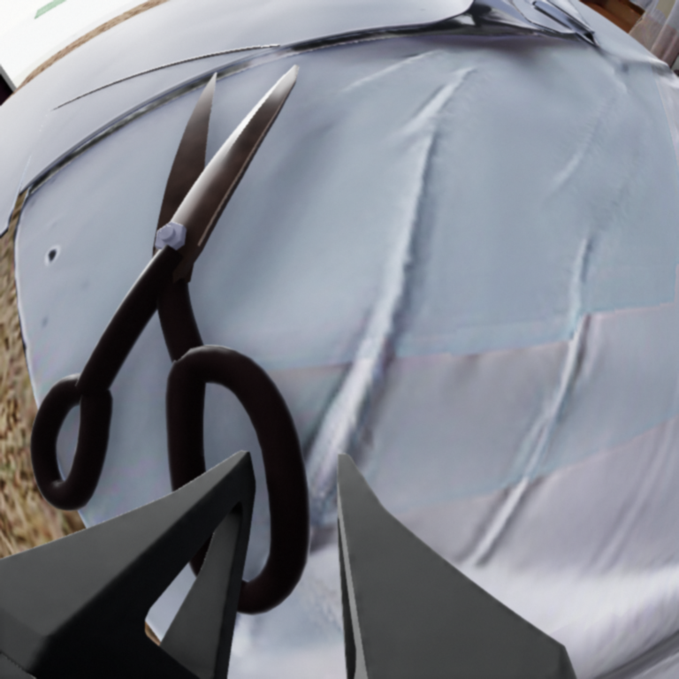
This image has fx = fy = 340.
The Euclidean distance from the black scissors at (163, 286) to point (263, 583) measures 10.1 centimeters.
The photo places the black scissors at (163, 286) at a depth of 10.3 centimeters.
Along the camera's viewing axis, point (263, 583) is 8.0 centimeters out.
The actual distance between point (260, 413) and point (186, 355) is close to 3.0 centimeters.
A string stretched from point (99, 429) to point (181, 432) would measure 3.6 centimeters.
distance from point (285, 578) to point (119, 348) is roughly 9.1 centimeters
